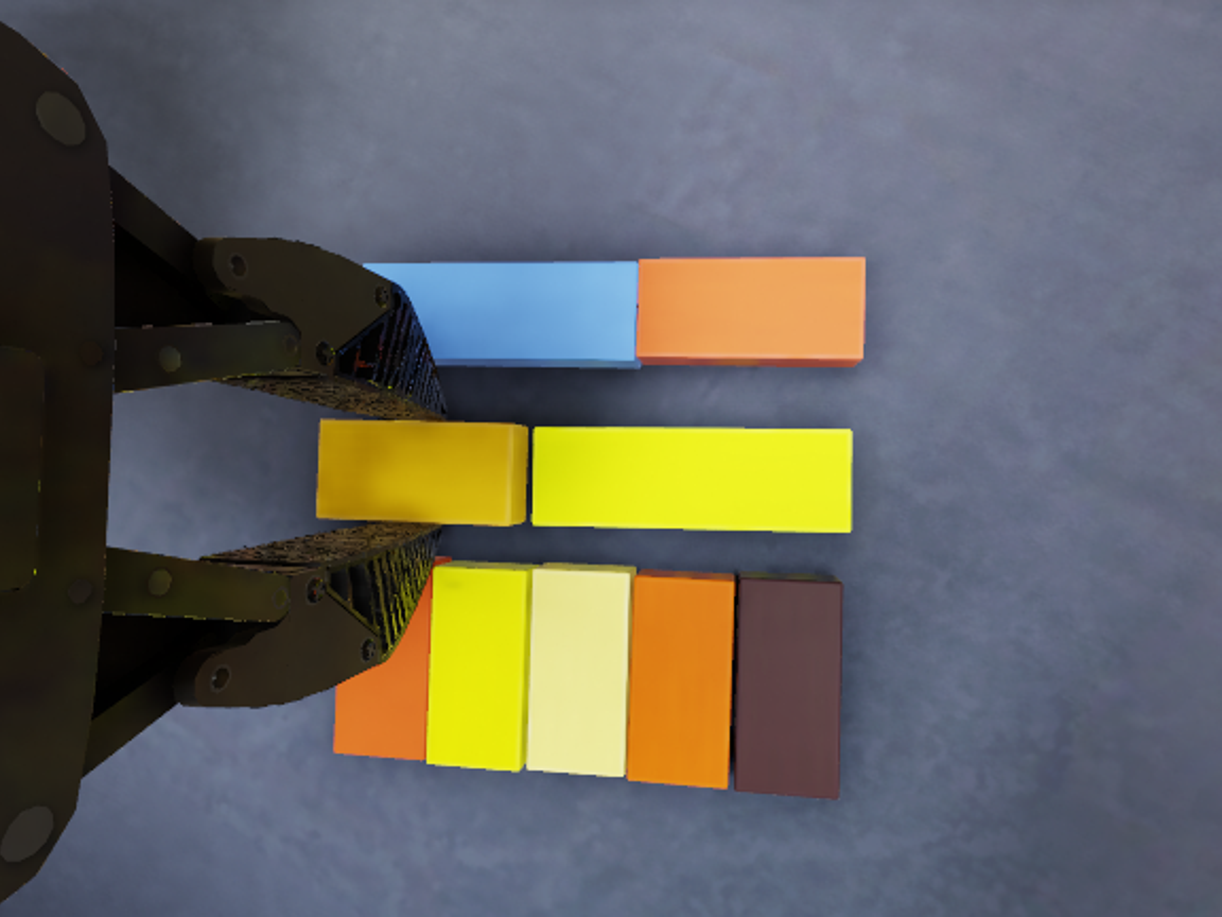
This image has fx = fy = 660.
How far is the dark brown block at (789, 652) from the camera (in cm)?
17.8
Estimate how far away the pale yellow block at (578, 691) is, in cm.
18.5
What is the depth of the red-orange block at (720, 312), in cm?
18.3
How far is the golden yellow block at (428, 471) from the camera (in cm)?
18.8
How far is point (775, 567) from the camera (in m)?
0.20
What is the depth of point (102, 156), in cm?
6.7
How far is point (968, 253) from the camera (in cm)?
19.1
